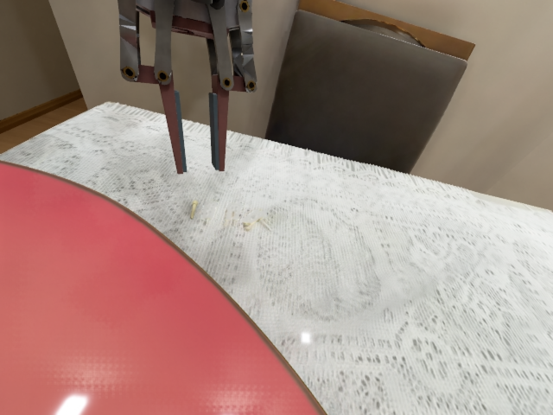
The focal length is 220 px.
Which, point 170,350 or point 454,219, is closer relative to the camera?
point 170,350

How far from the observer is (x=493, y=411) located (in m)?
0.20

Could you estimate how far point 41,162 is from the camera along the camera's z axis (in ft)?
0.98

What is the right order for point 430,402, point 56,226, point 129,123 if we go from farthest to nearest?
point 129,123 → point 430,402 → point 56,226

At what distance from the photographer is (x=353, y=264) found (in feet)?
0.95

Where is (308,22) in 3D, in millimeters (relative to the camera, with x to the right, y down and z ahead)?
(78, -459, 548)

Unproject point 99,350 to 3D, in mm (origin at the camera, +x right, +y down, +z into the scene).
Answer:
(-61, 49, 76)

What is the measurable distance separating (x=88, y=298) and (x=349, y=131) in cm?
66.6

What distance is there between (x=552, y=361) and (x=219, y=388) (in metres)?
0.39

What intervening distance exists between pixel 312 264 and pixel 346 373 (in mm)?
110

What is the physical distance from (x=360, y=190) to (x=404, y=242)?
0.12 m

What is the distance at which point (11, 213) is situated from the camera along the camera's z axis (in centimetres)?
10.5

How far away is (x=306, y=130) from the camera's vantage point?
64.9cm

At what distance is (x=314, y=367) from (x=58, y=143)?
17.96 inches

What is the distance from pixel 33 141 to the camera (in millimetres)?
326

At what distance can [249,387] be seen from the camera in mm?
83

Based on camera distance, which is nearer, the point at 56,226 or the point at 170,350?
the point at 170,350

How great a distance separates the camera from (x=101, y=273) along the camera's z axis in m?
0.10

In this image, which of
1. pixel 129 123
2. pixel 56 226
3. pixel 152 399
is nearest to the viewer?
pixel 152 399

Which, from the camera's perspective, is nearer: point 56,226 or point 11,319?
point 11,319

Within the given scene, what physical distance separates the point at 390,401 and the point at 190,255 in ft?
0.76

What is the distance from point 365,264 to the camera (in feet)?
0.96

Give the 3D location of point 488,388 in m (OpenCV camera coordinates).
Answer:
(0.206, 0.176, 0.215)
